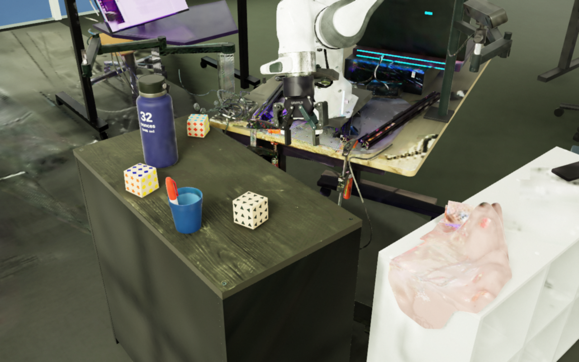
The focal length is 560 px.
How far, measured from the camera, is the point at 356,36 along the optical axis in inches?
48.07

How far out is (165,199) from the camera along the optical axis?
1355mm

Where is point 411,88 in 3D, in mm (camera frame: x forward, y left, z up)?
(1974, -434, 328)

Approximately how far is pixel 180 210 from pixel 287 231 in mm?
241

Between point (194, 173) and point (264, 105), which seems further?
point (264, 105)

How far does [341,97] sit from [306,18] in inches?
16.92

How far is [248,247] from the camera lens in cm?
119.5

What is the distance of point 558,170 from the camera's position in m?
1.740

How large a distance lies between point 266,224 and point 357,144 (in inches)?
19.36

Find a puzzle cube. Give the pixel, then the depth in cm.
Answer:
[246,208], 122.8 cm

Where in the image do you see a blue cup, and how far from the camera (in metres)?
[188,217], 1.207 metres

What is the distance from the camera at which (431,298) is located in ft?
4.251

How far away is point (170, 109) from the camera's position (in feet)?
4.666

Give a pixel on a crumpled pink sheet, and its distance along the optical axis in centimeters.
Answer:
[417,280], 131.6 centimeters

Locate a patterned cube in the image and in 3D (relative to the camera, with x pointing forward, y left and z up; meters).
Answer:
[145,178], at (1.346, 0.348, 0.005)

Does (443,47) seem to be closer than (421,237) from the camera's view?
No

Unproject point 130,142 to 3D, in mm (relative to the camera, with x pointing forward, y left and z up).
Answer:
(1610, 460, 110)

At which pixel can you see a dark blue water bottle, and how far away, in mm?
(163, 129), 1426 mm

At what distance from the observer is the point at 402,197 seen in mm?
2580

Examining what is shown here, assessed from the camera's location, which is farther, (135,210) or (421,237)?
(421,237)

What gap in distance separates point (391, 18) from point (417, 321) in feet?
3.559

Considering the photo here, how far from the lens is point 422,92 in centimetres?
198.1
